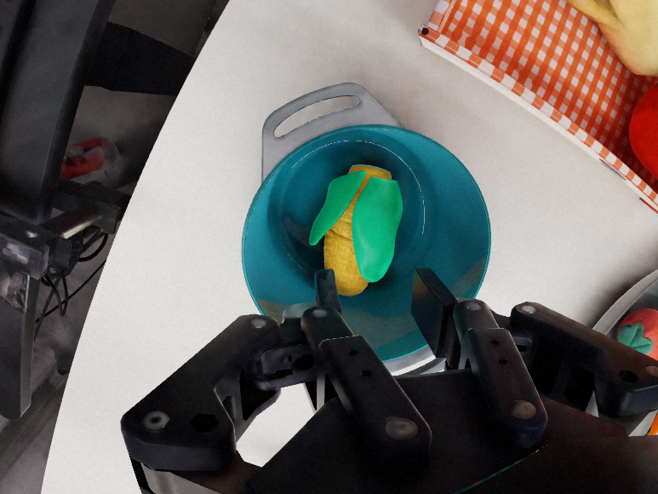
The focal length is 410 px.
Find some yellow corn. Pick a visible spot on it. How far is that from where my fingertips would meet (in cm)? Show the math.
Where the fingertips would meet: at (372, 290), depth: about 16.8 cm
Yellow corn: at (359, 255), depth: about 21.9 cm
Forward = object depth - fingertip depth = 21.9 - 16.8 = 5.1 cm
Right of the fingertips: about 0.1 cm
Down from the fingertips: about -0.9 cm
Total distance = sqrt(forward^2 + right^2 + down^2) = sqrt(5.1^2 + 0.1^2 + (-0.9)^2) = 5.2 cm
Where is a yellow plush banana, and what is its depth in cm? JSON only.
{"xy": [633, 23], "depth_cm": 17.2}
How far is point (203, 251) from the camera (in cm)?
26.3
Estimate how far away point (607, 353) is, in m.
0.085
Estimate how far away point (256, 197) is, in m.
0.172
